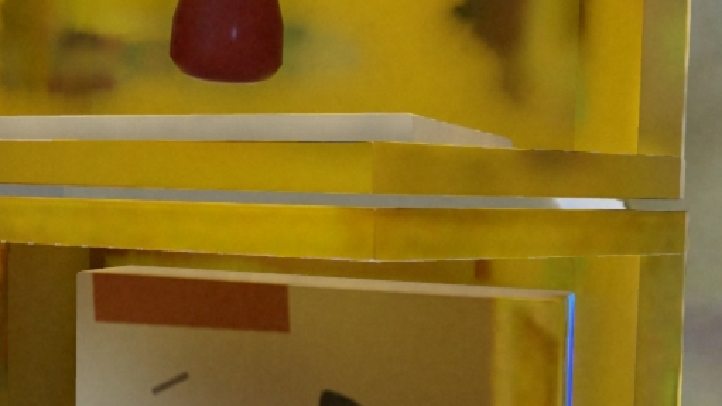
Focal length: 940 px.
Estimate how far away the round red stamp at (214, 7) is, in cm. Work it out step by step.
Real span: about 2.3 cm
Edge pixels: (176, 7), (279, 7)
Span in pixels = 279 - 176 = 103 px
Depth = focal length * real span / span in pixels = 940 * 2.3 / 103 = 21.0 cm
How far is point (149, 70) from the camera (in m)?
0.247
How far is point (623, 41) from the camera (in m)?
0.182
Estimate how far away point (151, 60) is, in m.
0.247
